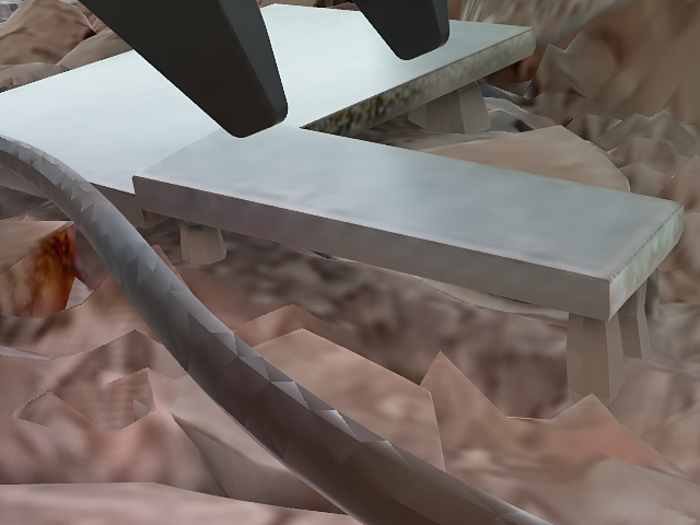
Checking: how far is the spot at (77, 198) from the spot at (123, 138) (inches)?
3 inches.
Looking at this photo, is the narrow grey offcut at pixel (511, 225) farther from the camera than the spot at (30, 147)? Answer yes or no.
No.
ok so the spot at (77, 198) and the spot at (333, 125), which one is further away from the camera in this shot
The spot at (333, 125).
Which of the two, the spot at (549, 133) or the spot at (474, 225), is further from the camera?
The spot at (549, 133).
Is the spot at (123, 138) nearer than 25 inches to the camera or not? Answer yes or no.
Yes.
